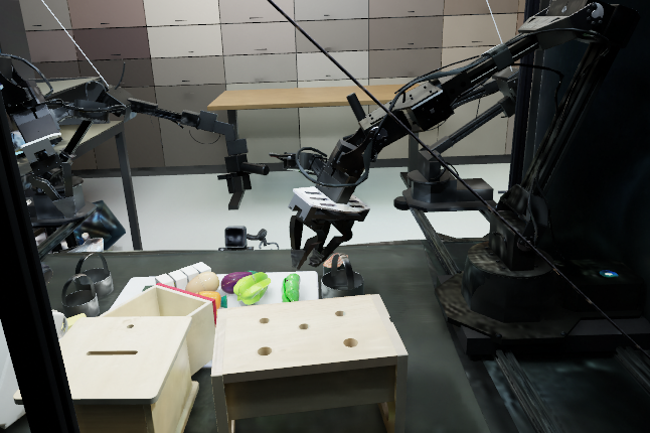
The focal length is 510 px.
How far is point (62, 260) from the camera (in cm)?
108.2
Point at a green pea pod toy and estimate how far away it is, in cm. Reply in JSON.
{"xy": [295, 294], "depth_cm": 84.8}
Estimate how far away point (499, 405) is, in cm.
64.0
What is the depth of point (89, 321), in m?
0.65
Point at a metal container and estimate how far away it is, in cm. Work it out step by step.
Location: (341, 276)
Edge pixels: (323, 276), (359, 273)
Size in pixels = √((359 - 323)² + (276 - 273)²) = 36 px
Actual size ≈ 6.6 cm
Depth = focal length × actual size / size in pixels = 510 × 6.6 / 36 = 93.5 cm
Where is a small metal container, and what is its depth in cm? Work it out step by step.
Location: (71, 308)
Edge pixels: (61, 297), (96, 294)
Size in pixels = √((96 - 61)² + (297 - 294)²) = 35 px
Actual size ≈ 5.9 cm
Depth = focal length × actual size / size in pixels = 510 × 5.9 / 35 = 86.0 cm
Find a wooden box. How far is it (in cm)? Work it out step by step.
Location: (257, 363)
Edge pixels: (212, 363), (407, 363)
Size in pixels = 407 - 212 = 195 px
Actual size ≈ 20.7 cm
Depth = focal length × actual size / size in pixels = 510 × 20.7 / 195 = 54.1 cm
